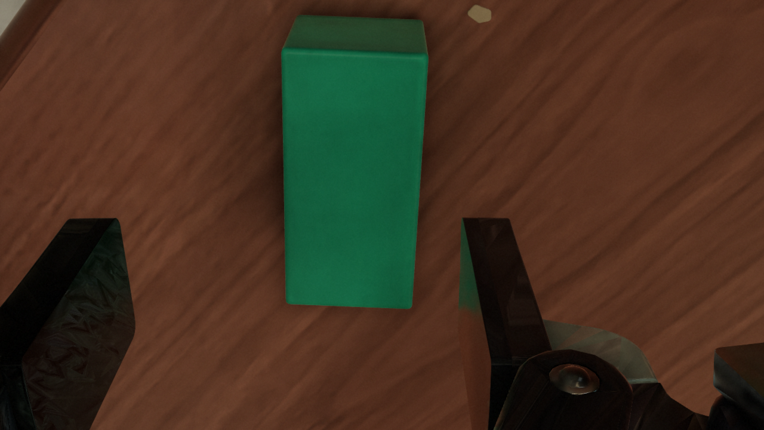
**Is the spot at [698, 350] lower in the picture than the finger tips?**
Yes

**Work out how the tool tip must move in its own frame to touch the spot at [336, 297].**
Right by 4 millimetres, then down by 33 millimetres, then forward by 41 millimetres

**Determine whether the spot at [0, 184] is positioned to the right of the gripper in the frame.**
No

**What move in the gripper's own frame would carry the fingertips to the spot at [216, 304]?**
Left by 31 millimetres, then down by 54 millimetres, then forward by 72 millimetres

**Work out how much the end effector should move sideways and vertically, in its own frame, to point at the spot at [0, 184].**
Left by 83 millimetres, then down by 18 millimetres

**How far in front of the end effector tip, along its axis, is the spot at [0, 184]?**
Around 72 millimetres

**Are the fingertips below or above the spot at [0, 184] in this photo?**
Below

